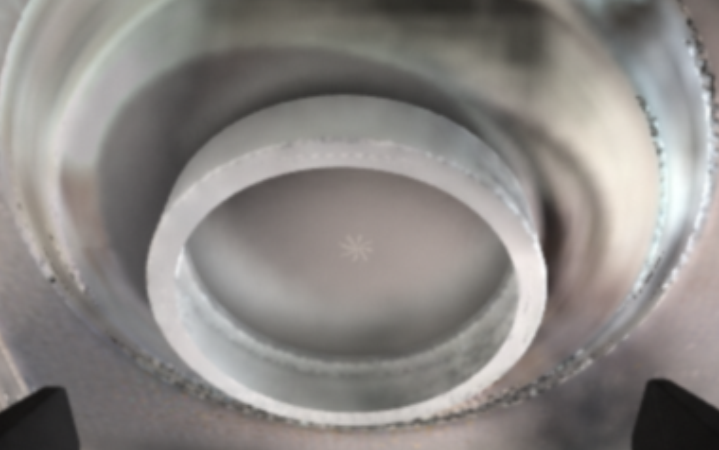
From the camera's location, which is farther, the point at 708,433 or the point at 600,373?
the point at 600,373

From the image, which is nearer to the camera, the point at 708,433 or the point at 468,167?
the point at 708,433

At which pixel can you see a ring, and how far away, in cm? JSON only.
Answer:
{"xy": [248, 157], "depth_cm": 10.9}

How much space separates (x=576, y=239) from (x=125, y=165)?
3.45 inches

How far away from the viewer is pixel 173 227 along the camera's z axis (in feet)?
0.39

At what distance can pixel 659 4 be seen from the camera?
11.7cm

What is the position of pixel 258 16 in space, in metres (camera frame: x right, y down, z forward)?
(-0.016, -0.033, 0.113)

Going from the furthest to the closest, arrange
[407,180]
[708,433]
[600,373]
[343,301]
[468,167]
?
1. [600,373]
2. [343,301]
3. [407,180]
4. [468,167]
5. [708,433]

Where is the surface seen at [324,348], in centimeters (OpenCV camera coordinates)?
(-0.8, 2.8, 16.2)

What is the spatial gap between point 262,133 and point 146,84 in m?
0.02

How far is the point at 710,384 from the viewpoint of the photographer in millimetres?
178

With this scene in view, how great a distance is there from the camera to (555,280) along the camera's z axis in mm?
147

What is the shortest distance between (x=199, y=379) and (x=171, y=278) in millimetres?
52

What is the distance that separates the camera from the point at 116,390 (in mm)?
185

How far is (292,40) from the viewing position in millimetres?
115

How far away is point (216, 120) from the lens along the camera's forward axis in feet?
0.41

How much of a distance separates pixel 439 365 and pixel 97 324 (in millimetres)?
81

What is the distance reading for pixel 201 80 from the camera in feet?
0.40
